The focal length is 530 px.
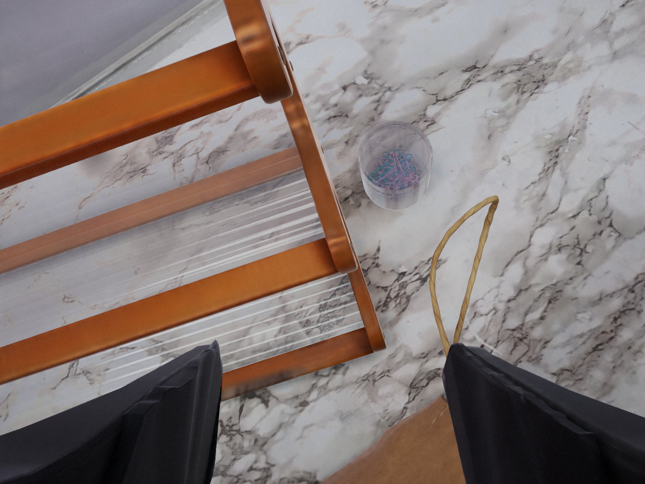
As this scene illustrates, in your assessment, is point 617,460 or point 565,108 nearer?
point 617,460

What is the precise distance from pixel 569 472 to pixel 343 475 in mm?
236

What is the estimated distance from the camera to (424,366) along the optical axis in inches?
17.06

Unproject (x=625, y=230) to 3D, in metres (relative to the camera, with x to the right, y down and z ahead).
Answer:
(0.248, -0.009, 0.434)

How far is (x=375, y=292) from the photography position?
0.452 meters

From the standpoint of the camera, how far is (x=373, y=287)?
0.454 metres

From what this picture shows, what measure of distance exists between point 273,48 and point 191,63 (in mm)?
34

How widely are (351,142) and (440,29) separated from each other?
5.43 inches

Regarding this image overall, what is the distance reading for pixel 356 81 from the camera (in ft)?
1.637

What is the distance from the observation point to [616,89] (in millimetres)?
462

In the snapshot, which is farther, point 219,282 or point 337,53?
point 337,53

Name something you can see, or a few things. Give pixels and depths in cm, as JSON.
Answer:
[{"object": "small round jar", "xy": [403, 202], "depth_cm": 44.3}, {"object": "clear plastic container", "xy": [386, 165], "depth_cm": 41.5}]

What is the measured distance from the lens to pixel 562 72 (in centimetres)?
47.2

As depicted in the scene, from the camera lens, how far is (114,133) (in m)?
0.184

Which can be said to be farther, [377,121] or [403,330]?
[377,121]

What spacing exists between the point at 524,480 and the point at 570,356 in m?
0.382

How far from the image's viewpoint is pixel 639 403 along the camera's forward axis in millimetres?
405

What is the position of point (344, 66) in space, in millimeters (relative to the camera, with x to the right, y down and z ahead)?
(21, -167, 504)
